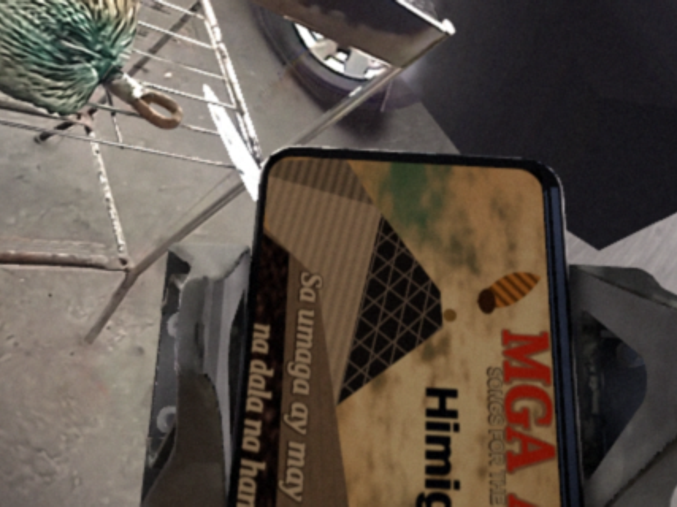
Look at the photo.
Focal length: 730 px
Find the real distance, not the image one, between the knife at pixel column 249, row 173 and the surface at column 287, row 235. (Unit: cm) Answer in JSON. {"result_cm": 69.8}
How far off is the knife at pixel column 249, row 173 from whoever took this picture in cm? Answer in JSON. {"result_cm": 85.3}
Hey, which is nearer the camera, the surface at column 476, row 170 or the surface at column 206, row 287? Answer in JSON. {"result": "surface at column 206, row 287"}
